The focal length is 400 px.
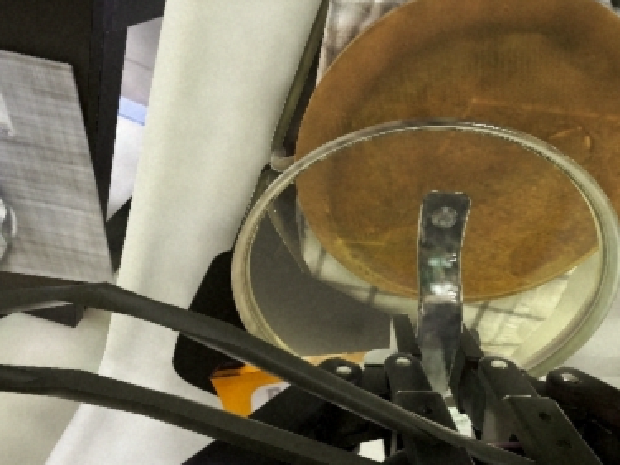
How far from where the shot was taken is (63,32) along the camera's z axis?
1.303 ft

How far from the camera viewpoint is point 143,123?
116.2cm

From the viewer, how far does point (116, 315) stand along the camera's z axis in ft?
1.15

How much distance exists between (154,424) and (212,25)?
14.00 inches

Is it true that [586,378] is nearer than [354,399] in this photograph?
No

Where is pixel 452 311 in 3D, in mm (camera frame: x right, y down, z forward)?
(48, 27, 130)

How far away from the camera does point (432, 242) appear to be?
0.460ft

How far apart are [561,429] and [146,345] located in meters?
0.37

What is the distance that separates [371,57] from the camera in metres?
0.17

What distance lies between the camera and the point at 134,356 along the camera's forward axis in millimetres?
389

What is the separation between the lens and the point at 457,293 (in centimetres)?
13.2

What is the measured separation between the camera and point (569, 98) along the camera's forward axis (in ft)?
0.54

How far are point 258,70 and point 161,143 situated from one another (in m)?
0.07

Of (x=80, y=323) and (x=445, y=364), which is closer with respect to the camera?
(x=445, y=364)

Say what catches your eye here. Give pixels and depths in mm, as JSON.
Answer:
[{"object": "grey placemat", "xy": [48, 161], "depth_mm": 477}]

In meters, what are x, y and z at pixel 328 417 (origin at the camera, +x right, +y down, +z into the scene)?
(0.006, 0.053, 0.114)

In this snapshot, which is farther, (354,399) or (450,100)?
(450,100)

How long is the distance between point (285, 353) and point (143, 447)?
373mm
